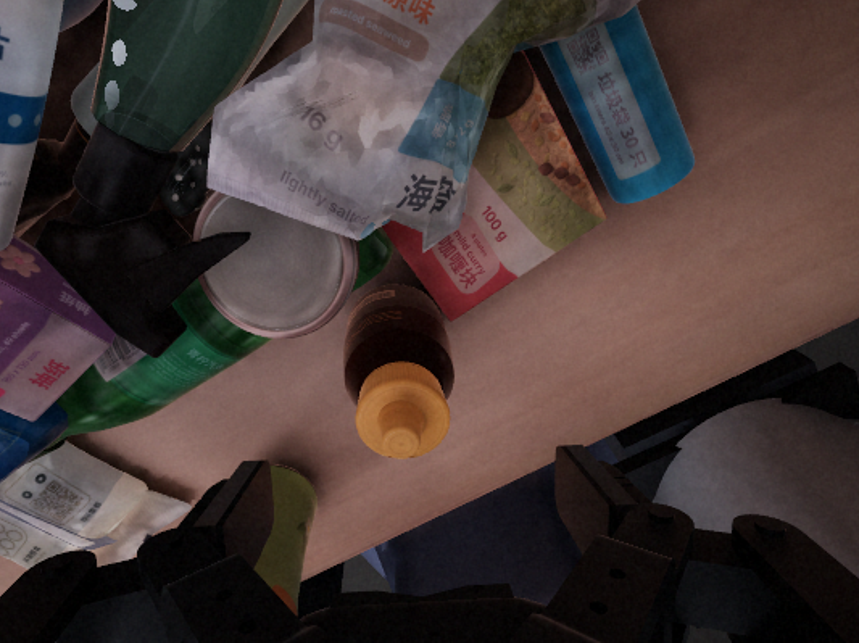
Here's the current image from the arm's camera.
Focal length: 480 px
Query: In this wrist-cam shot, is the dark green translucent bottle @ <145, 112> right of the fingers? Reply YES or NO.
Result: NO
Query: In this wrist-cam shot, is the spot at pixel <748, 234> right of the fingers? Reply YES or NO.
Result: YES
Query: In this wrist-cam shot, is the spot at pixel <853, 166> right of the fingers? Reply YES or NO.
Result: YES
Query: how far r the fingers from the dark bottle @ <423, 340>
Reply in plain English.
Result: Approximately 9 cm.
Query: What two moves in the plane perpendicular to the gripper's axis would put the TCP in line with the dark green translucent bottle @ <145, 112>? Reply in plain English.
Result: Go 10 cm to the left and 12 cm up.
